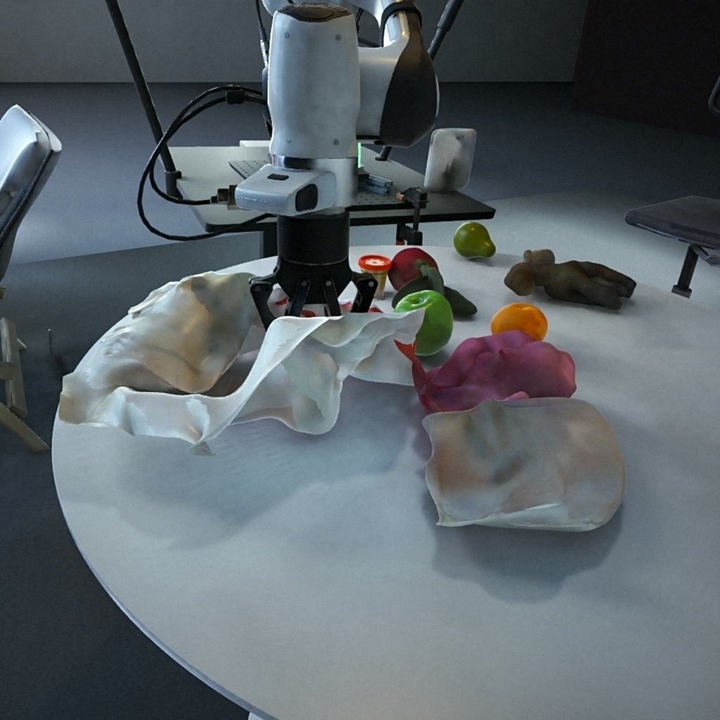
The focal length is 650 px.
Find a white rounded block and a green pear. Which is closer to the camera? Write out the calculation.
White rounded block: pixel (460, 144), depth ≈ 142.6 cm
Green pear: pixel (474, 244), depth ≈ 117.6 cm
Comparison: 117.6 < 142.6
Closer: green pear
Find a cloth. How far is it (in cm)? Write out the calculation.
Pixel: (550, 468)
Edge pixels: (425, 464), (624, 464)
Size in the image = 624 − 425 = 199 px
Actual size ≈ 19.2 cm
Depth = focal length × actual size / size in the image = 650 × 19.2 / 199 = 62.7 cm
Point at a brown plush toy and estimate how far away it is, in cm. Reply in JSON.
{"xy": [576, 275], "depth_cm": 102.8}
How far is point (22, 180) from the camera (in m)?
1.574
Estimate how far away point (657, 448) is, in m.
0.709
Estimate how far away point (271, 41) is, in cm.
59.5
